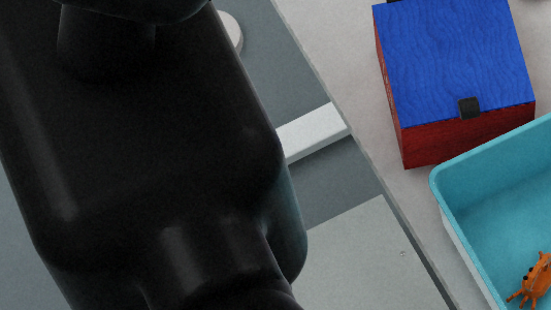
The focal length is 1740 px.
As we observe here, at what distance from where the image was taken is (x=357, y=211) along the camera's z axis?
7.844 ft

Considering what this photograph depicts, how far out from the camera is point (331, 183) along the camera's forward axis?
253.6 cm

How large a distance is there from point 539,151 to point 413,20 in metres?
0.177

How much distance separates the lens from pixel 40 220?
4.182ft

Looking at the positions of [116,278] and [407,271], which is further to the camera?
[407,271]

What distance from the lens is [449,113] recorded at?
5.386ft

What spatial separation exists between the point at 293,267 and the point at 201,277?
181mm

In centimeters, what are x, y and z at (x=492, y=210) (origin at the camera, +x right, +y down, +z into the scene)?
(21.0, 5.3, 168.5)

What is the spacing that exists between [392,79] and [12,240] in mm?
1031

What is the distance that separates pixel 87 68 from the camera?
1293 millimetres

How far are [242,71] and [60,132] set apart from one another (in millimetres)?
146

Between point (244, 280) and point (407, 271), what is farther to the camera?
point (407, 271)

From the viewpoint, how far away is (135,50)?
1280 millimetres

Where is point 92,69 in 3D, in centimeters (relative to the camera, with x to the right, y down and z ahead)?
(-13.5, -6.3, 129.2)

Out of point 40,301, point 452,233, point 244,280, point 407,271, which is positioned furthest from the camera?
point 40,301

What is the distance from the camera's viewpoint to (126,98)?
4.263 ft

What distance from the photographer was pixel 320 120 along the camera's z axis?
8.339ft
